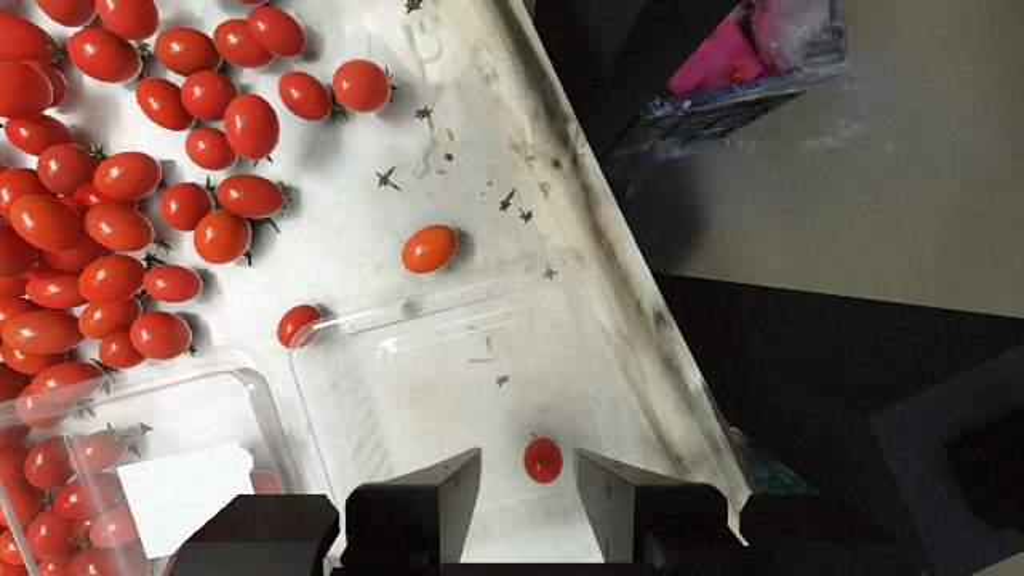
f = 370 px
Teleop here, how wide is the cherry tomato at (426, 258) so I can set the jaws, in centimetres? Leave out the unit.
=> 2.5
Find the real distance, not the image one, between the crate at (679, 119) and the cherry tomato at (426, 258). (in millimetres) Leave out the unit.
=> 765
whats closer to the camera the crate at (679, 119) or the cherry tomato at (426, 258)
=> cherry tomato
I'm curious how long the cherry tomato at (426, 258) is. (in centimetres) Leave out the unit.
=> 3.5
